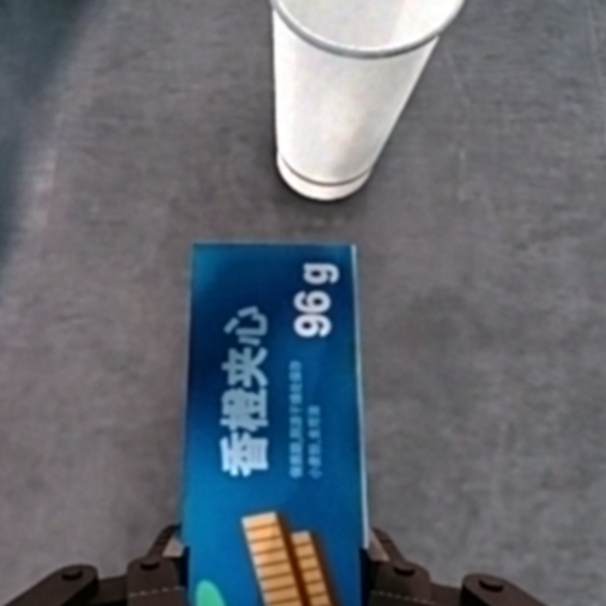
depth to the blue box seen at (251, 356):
133 millimetres
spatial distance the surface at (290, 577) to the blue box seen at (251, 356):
67 millimetres
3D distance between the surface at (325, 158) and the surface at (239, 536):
182 millimetres
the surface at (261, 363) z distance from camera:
132 millimetres
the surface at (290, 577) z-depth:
104 millimetres
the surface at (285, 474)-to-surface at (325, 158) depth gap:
118 millimetres
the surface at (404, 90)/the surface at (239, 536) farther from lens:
The surface at (404, 90)
